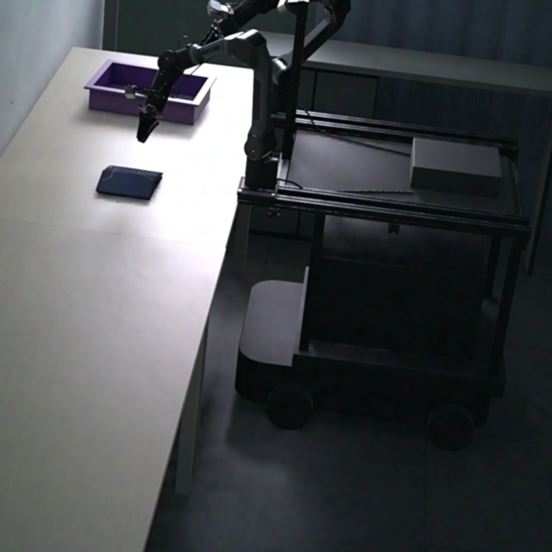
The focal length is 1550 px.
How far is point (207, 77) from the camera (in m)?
4.998
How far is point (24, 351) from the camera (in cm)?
351.3
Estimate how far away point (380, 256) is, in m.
4.641
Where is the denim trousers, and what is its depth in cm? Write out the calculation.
Location: (137, 189)
Edge pixels: (99, 178), (157, 186)
Span in pixels = sqrt((157 - 99)^2 + (186 - 178)^2) = 59 px
Real span: about 16.2 cm
Depth = focal length * real span / span in pixels = 1550 * 16.2 / 59 = 425.6 cm
